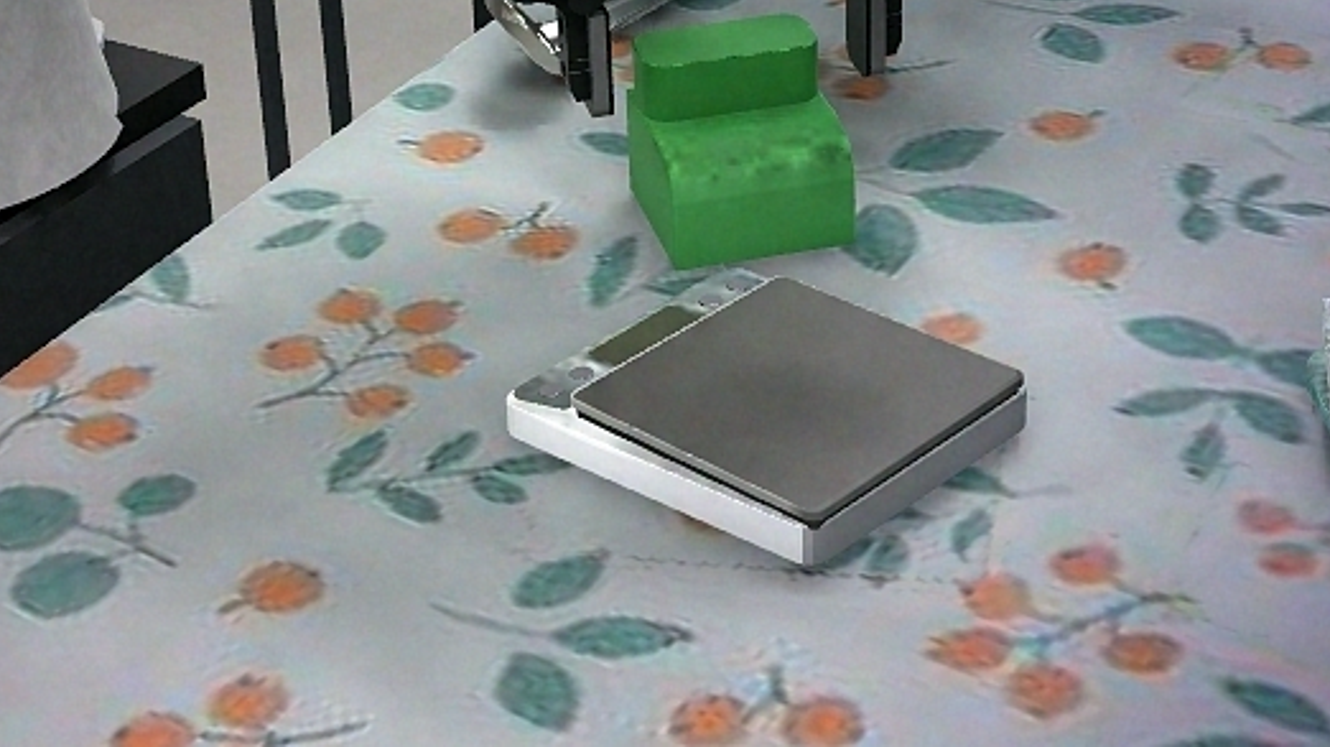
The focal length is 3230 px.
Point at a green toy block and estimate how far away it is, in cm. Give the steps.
Pixel: (740, 133)
Edges: (718, 23), (754, 260)
Apparent span = sqrt((754 - 718)**2 + (260 - 23)**2) = 240 px
Actual span ~ 8.2 cm
Depth = focal length * actual span / apparent span = 3230 * 8.2 / 240 = 110.4 cm
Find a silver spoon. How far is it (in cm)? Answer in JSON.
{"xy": [628, 8], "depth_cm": 122.0}
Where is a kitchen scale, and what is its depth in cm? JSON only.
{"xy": [658, 404], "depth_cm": 94.3}
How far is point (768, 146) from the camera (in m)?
1.05
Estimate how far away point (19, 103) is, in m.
1.10
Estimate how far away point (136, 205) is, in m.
1.15
